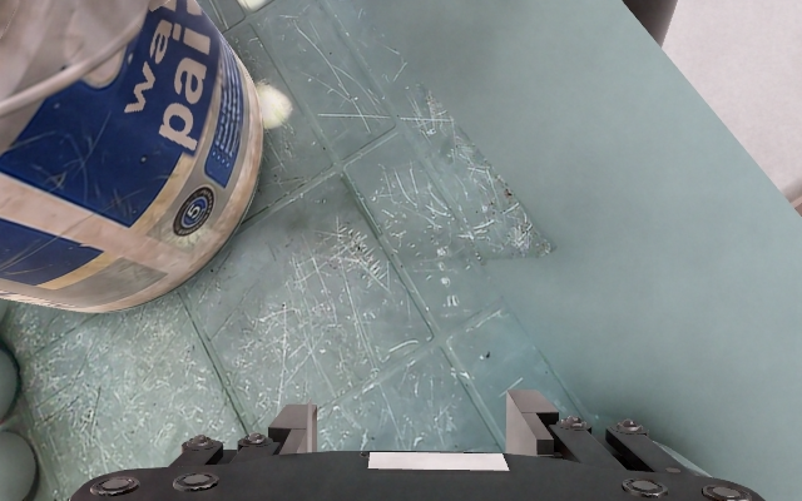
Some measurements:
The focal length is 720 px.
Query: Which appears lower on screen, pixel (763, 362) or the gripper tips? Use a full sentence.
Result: In the image, the gripper tips appear lower than pixel (763, 362).
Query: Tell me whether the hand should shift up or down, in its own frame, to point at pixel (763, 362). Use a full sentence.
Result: For pointing at pixel (763, 362), the required vertical shift in the tool frame is down.
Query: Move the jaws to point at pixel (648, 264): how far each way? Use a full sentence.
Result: To point right at pixel (648, 264), I need to shift 4.7 inches to the right and 1.0 inches up.
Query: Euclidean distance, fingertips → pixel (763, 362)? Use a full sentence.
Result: The separation between the fingertips and pixel (763, 362) measures 9.4 inches.
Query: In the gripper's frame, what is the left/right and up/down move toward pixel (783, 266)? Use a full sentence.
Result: The planar move that aligns the end effector with pixel (783, 266) is 7.0 inches to the right and 1.0 inches up.
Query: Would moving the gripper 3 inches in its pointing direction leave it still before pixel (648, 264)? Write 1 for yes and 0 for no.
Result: 1
